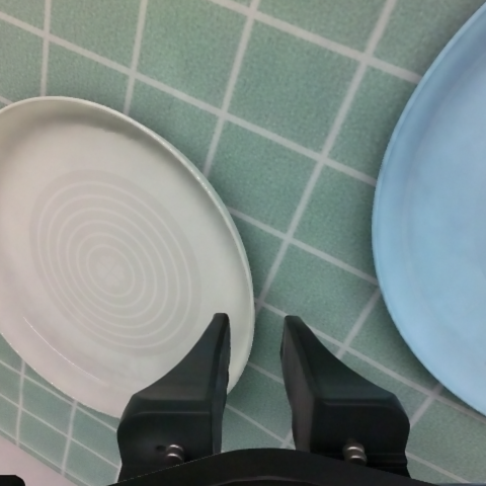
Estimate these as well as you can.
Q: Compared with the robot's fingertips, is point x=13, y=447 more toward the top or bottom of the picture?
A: bottom
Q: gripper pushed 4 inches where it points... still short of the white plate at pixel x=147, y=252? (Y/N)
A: N
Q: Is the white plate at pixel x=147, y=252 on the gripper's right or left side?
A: left
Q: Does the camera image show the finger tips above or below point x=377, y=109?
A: below
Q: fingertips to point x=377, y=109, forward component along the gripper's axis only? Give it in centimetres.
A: around 2.9 centimetres
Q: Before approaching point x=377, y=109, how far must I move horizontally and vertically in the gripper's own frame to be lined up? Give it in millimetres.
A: right by 46 millimetres and up by 84 millimetres
